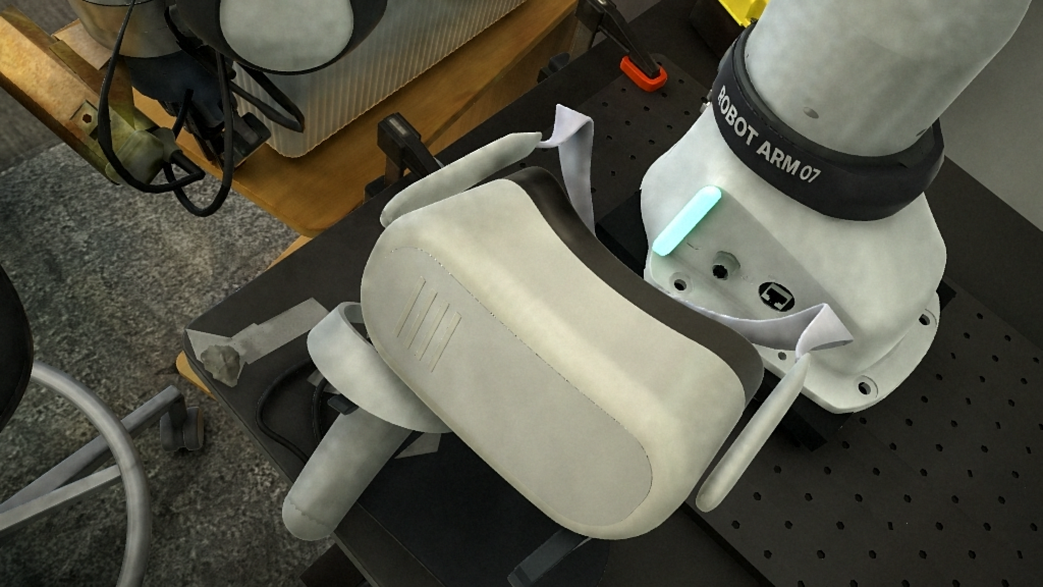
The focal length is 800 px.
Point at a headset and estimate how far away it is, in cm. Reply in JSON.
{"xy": [607, 442], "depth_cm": 29.9}
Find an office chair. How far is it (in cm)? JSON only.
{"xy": [77, 482], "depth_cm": 93.4}
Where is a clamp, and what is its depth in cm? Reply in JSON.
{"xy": [591, 24], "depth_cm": 68.0}
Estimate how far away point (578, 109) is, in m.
0.647
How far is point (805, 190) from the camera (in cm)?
43.7
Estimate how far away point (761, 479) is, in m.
0.515
